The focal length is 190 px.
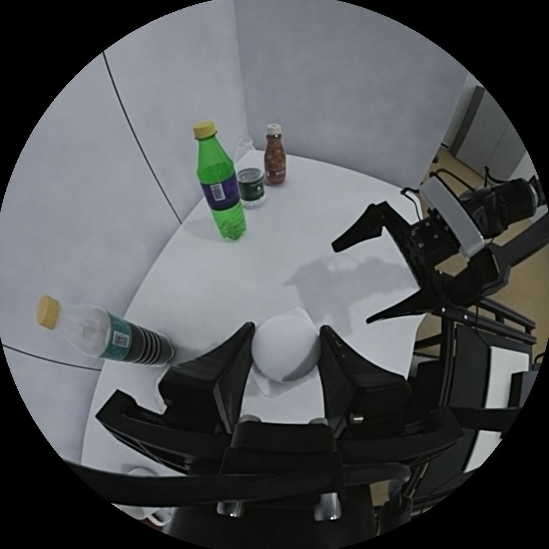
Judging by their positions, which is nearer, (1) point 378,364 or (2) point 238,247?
(1) point 378,364

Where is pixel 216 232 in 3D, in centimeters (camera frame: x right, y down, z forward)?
(-12.8, -9.3, 41.3)

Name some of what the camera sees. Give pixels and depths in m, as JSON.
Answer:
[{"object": "cola bottle", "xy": [93, 338], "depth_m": 0.131}, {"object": "green soda bottle", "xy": [221, 198], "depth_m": 0.286}, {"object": "brown coffee bottle", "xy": [271, 154], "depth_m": 0.395}]

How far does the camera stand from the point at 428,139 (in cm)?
30.6

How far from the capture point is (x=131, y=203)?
272mm

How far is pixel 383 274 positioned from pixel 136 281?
52.0 cm

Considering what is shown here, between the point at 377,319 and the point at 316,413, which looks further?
the point at 316,413

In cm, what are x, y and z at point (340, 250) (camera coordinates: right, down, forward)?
(8.2, -3.1, 23.3)

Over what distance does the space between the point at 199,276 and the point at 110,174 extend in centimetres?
25.9

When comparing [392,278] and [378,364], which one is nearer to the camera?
[378,364]

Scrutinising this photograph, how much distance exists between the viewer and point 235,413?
0.239 ft

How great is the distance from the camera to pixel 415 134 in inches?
12.60

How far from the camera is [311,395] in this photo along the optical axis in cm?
26.2

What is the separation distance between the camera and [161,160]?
294 millimetres

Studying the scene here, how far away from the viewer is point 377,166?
464 millimetres

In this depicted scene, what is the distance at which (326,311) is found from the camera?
0.326 m

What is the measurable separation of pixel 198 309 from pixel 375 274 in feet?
1.150

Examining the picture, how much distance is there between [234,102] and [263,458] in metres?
0.646
